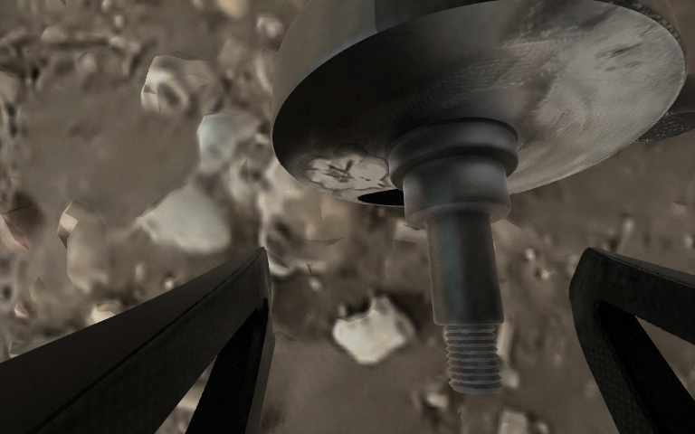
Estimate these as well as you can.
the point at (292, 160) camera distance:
3.9 inches
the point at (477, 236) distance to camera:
3.2 inches
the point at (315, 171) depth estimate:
4.2 inches
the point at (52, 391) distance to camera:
1.1 inches
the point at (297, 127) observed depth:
3.2 inches
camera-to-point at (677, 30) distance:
2.3 inches
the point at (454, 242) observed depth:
3.2 inches
